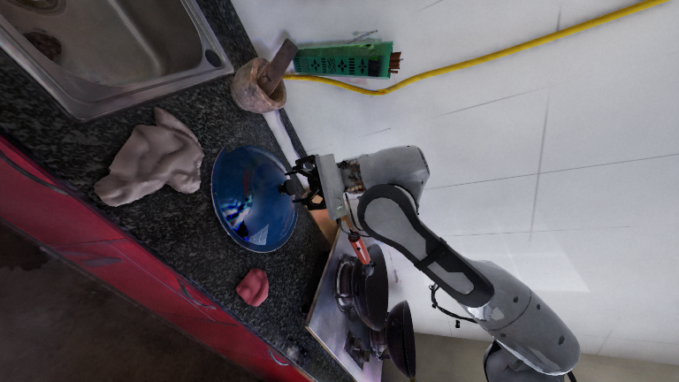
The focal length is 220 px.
- depth of the spot at pixel (480, 352) (cm): 126.9
- the beige cloth at pixel (148, 148) camera depth (cm): 37.3
- camera-to-blue wok lid at pixel (244, 178) distance (cm): 53.1
- nearer item, the black pan at pixel (394, 331) vs the stone mortar at pixel (246, 87): stone mortar
